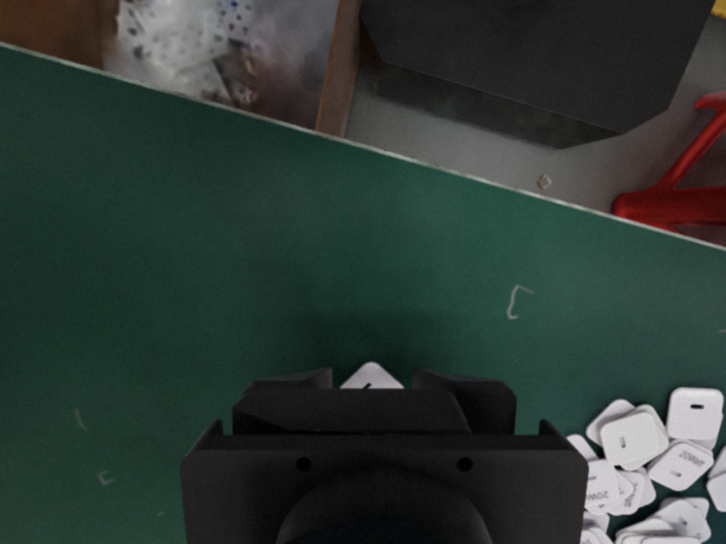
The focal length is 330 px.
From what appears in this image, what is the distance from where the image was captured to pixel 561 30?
59.2 cm

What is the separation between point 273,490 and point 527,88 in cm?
73.9

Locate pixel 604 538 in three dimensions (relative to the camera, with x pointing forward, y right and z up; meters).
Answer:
(0.209, 0.153, -0.169)

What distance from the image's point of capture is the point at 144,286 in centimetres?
18.1

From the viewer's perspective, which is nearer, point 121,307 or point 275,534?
point 275,534

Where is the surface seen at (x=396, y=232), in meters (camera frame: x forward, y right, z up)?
(0.174, 0.018, 0.021)

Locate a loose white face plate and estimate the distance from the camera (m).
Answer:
[682, 413], 0.194 m

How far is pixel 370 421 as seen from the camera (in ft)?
0.309

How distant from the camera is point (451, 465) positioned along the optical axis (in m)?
0.082

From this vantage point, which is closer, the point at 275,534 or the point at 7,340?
the point at 275,534

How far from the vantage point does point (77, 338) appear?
0.616ft

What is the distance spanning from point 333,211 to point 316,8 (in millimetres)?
657

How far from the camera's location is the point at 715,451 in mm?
205

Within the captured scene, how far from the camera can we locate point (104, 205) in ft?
0.561

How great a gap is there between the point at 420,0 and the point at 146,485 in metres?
0.760

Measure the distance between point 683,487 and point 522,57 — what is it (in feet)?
2.186

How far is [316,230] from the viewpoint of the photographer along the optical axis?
6.85 inches

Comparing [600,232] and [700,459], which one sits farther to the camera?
[700,459]
